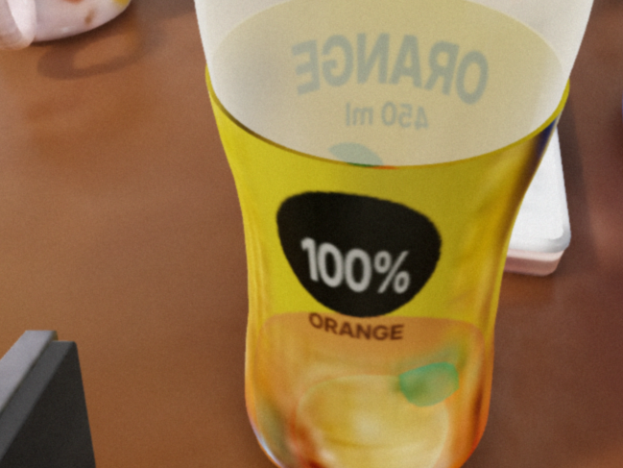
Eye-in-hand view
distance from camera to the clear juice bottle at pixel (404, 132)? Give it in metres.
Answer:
From the lens, the clear juice bottle at pixel (404, 132) is about 0.093m away.
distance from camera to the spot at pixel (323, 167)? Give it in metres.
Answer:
From the lens, the spot at pixel (323, 167) is about 0.100m away.
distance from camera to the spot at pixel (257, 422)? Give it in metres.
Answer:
From the lens, the spot at pixel (257, 422) is about 0.175m away.
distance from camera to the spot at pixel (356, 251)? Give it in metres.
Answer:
From the lens, the spot at pixel (356, 251) is about 0.114m away.
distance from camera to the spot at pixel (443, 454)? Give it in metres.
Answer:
From the lens, the spot at pixel (443, 454) is about 0.162m away.
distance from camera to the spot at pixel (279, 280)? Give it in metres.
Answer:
From the lens, the spot at pixel (279, 280) is about 0.132m away.
